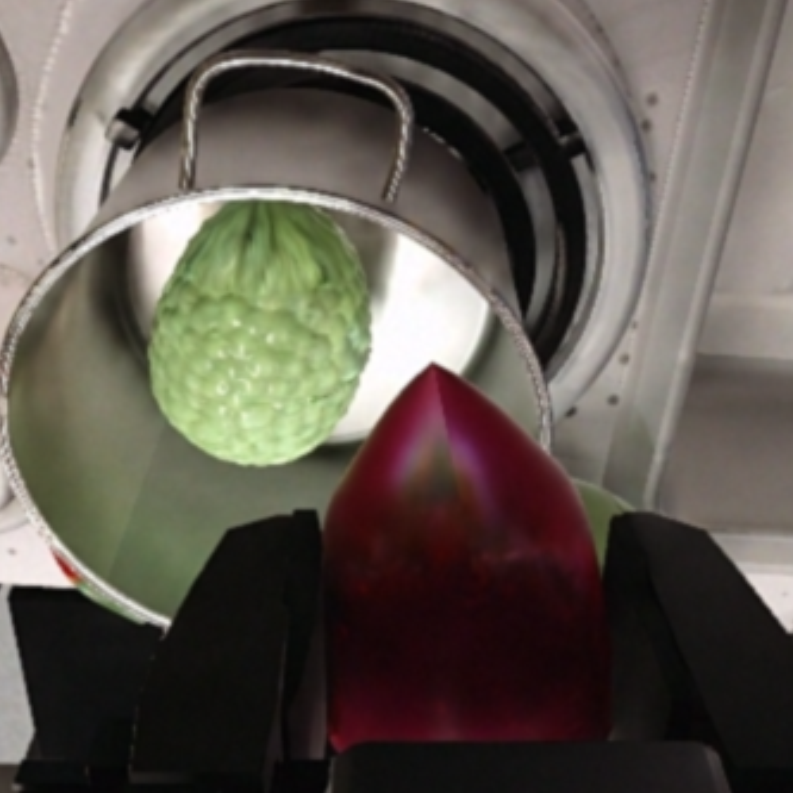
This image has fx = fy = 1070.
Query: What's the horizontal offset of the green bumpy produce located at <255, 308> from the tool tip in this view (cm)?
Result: left 3.4 centimeters
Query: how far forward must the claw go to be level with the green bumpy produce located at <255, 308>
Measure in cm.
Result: 5.6 centimeters
